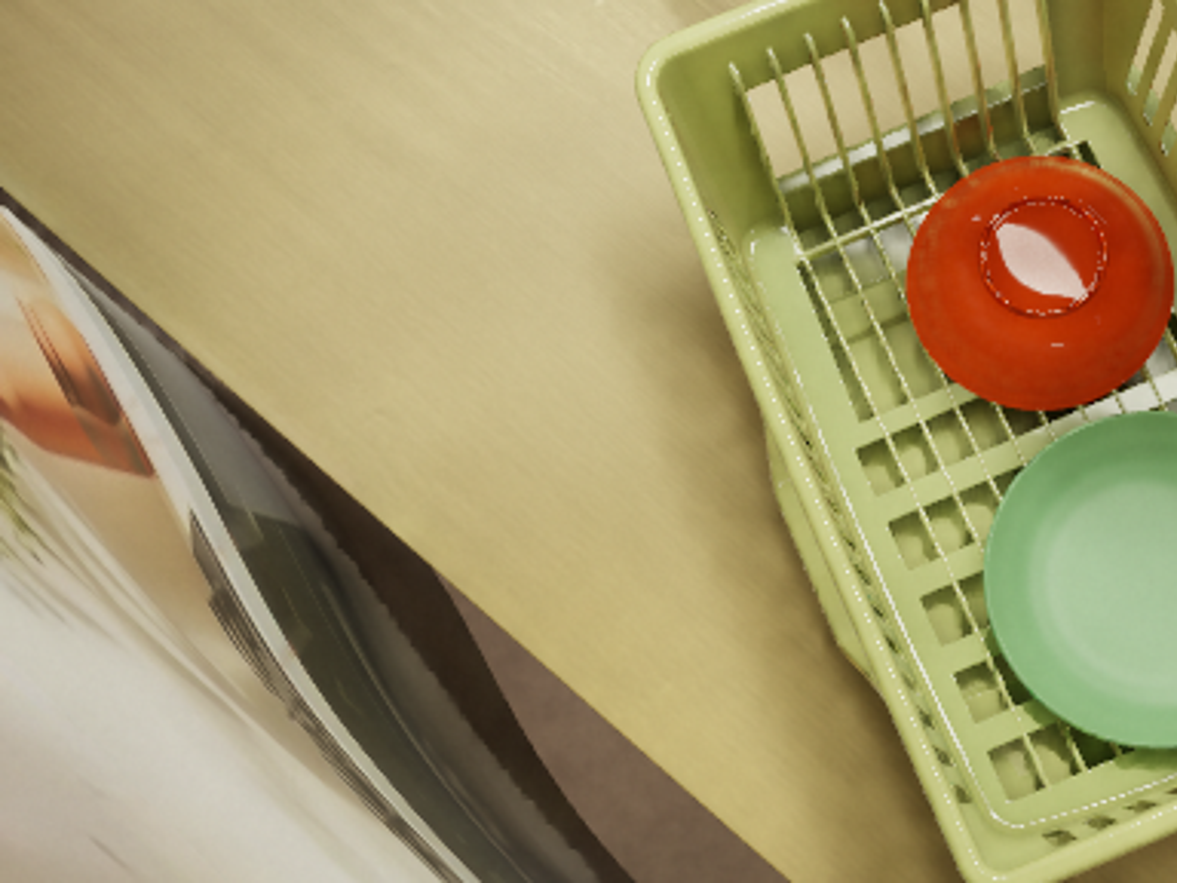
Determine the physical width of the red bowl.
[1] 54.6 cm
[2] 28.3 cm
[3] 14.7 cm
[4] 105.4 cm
3
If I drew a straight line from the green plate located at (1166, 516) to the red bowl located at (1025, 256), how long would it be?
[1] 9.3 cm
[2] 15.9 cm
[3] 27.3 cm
2
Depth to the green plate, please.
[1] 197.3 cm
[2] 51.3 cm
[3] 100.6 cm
3
